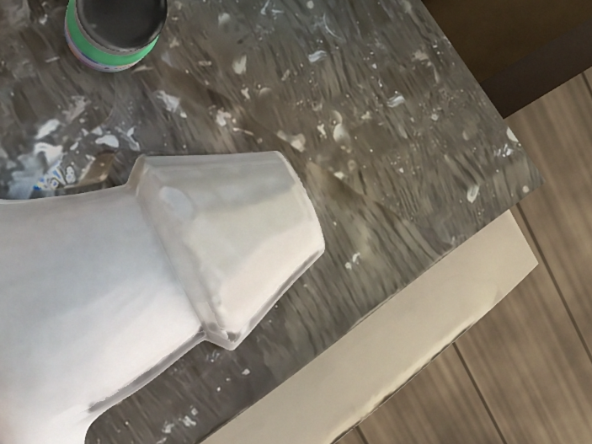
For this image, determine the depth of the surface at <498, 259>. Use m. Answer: 0.539 m
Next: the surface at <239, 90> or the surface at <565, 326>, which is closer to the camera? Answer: the surface at <239, 90>
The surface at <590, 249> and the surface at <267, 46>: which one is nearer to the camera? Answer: the surface at <267, 46>
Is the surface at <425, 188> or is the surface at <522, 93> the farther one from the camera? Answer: the surface at <522, 93>
